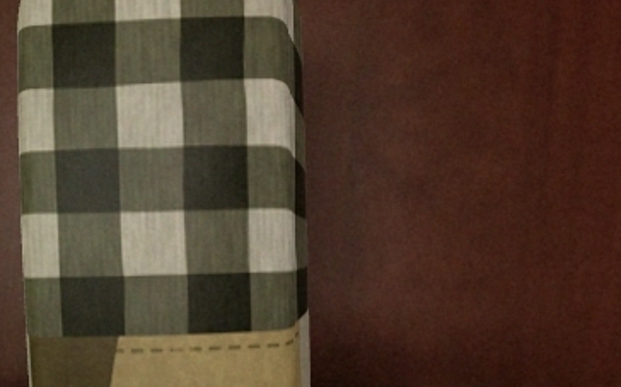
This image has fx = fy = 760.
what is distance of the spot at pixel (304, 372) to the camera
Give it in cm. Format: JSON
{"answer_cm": 16.6}
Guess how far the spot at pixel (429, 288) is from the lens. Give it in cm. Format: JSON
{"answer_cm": 35.9}
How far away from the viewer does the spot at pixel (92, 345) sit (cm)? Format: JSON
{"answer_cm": 15.0}
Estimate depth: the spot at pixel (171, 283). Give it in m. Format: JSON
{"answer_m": 0.151}
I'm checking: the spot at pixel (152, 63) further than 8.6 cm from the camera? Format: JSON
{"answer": true}
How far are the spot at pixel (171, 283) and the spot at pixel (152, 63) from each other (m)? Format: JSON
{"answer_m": 0.045}
